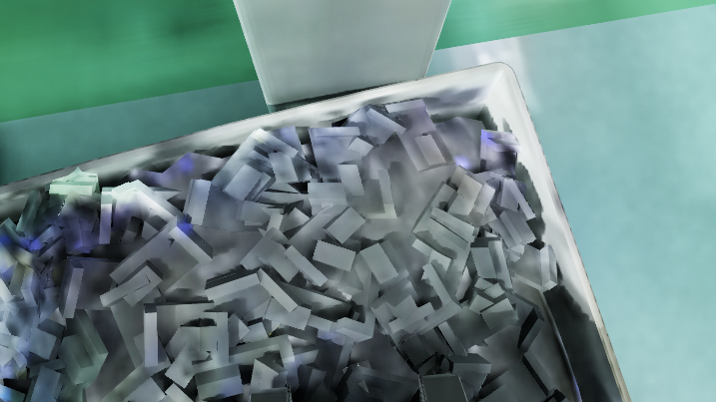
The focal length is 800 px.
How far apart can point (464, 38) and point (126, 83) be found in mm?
113

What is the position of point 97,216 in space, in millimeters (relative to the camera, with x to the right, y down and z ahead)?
(-63, 4, 192)

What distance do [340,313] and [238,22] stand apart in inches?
4.72

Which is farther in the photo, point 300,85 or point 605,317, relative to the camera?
point 605,317

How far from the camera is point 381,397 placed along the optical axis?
0.19 metres

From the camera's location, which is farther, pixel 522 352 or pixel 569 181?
pixel 569 181

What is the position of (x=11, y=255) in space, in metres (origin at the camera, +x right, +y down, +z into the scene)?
(-0.081, 0.013, 0.187)

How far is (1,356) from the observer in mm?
181

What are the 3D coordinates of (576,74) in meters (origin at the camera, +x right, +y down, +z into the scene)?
(0.072, -0.042, 0.267)

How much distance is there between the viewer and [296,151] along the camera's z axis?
0.20 m

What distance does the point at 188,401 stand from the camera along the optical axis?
0.18 m

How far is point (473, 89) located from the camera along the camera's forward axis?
212 mm

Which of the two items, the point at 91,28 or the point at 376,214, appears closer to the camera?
the point at 376,214

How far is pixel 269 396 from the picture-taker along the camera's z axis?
0.17 meters

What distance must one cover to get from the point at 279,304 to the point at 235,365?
0.02 meters

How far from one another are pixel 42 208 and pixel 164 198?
1.19 inches

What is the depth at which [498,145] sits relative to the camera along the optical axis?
20.4 cm

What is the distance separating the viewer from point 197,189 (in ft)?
0.62

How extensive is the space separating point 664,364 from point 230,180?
15.1 centimetres

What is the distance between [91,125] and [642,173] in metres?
0.18

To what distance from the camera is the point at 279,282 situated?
0.613ft
